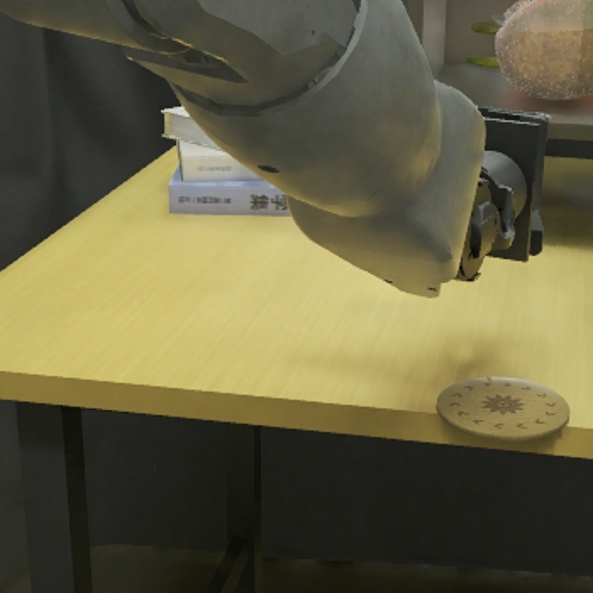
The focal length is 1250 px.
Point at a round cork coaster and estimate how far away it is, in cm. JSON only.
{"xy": [483, 409], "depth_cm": 91.0}
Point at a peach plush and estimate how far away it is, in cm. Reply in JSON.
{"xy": [568, 46], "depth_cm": 124.5}
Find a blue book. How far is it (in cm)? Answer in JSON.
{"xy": [232, 192], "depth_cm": 134.4}
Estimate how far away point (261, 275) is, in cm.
117.8
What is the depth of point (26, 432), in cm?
105.4
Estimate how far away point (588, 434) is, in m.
0.90
